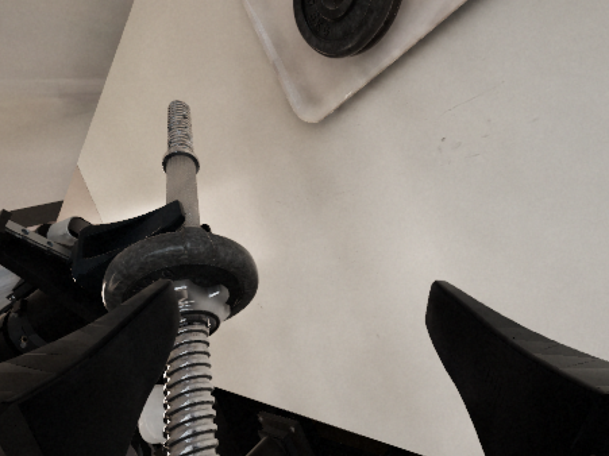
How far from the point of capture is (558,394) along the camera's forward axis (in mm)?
66

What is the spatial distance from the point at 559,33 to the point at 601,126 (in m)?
0.063

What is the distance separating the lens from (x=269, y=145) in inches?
15.67

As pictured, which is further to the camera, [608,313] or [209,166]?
[209,166]

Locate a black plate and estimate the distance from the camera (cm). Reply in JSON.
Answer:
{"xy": [367, 12], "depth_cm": 23.4}

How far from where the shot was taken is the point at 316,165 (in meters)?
0.357

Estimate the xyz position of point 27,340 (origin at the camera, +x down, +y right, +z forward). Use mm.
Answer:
(77, -190, 216)

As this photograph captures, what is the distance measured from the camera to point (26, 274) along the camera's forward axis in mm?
192

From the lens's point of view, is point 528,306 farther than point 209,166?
No

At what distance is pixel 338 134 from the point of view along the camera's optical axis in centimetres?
32.5

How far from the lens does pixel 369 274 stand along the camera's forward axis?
35.5 centimetres

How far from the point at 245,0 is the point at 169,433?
387 mm

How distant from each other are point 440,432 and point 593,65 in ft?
1.213

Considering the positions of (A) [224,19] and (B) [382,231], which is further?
(A) [224,19]

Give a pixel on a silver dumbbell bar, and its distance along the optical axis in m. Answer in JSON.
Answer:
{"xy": [184, 448], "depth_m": 0.137}

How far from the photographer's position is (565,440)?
64mm

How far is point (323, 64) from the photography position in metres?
0.306

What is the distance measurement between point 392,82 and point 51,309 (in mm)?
313

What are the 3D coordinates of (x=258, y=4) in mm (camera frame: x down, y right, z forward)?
(-236, -49, 333)
